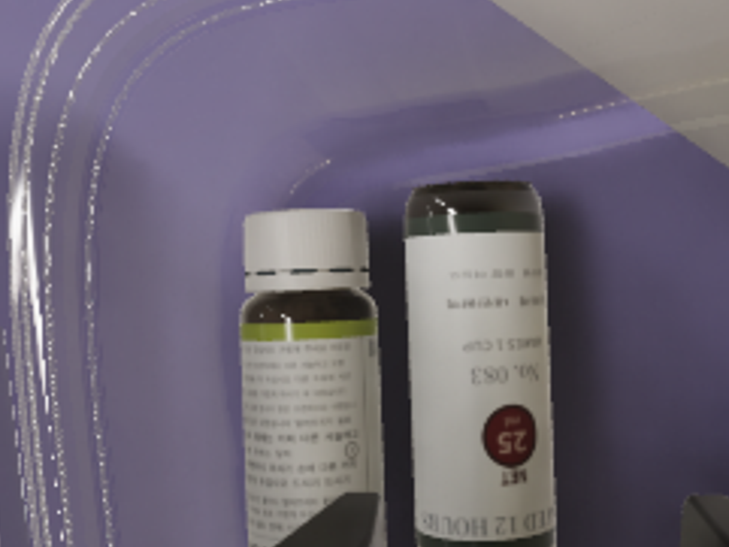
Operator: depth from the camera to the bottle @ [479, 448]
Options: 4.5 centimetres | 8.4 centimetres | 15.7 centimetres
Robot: 15.7 centimetres
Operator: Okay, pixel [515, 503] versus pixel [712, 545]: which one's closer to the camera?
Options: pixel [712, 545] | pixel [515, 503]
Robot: pixel [712, 545]
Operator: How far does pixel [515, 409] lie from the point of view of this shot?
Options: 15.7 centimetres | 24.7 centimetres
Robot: 15.7 centimetres
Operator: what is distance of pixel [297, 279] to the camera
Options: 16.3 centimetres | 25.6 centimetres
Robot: 16.3 centimetres
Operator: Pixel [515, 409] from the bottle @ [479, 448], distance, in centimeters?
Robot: 0.9 centimetres.
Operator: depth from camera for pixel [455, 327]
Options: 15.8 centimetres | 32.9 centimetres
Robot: 15.8 centimetres
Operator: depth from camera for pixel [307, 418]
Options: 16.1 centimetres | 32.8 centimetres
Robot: 16.1 centimetres
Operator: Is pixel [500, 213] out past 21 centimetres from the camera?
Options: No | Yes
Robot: No
